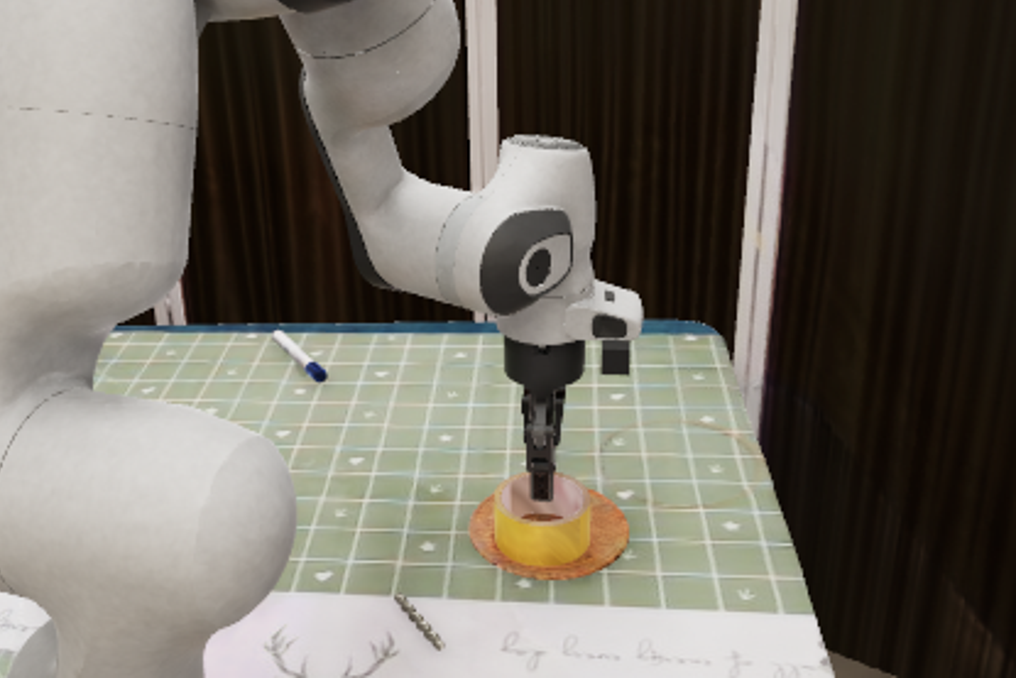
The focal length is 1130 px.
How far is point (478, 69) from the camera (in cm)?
195.1
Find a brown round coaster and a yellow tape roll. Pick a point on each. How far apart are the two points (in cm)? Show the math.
Brown round coaster: pixel (608, 551), depth ~ 106.0 cm
Yellow tape roll: pixel (510, 498), depth ~ 109.9 cm
Offset in the image plane ~ 9.8 cm
Depth offset = 109.9 - 106.0 = 3.9 cm
Distance = sqrt(offset in the image plane**2 + depth offset**2) = sqrt(9.8**2 + 3.9**2) = 10.5 cm
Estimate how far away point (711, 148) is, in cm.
163.8
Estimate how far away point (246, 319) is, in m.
2.02
